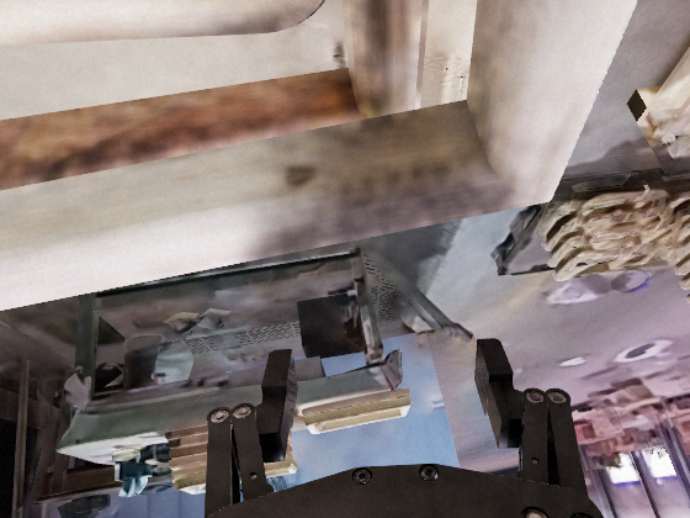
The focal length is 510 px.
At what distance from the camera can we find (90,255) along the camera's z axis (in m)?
0.186

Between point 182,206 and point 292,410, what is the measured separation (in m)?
0.081

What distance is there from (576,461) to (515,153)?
92 millimetres

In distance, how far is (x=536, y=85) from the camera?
0.441 ft

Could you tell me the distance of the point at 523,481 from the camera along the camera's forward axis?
0.122m

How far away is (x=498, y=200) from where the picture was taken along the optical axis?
184 millimetres

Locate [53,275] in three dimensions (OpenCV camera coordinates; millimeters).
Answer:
(-103, 6, 189)

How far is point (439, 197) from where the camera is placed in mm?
181

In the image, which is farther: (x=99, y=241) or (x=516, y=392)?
(x=99, y=241)

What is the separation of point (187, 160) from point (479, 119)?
10.8 centimetres

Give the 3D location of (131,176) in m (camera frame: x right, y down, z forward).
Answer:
(-0.079, -0.031, 0.195)

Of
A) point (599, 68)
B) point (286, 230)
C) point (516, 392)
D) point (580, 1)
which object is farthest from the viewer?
point (286, 230)

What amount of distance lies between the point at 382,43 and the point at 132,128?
136 mm

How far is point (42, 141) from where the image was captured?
0.873ft

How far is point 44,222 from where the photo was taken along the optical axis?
0.191m

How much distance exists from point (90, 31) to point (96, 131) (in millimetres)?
58

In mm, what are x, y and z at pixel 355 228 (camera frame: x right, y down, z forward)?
(4, -11, 187)

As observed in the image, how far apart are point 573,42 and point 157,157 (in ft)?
0.680

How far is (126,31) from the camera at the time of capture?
0.280 meters

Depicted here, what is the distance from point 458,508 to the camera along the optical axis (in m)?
0.117

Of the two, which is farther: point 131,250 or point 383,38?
point 383,38

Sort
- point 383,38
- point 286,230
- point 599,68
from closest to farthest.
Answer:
point 599,68
point 286,230
point 383,38
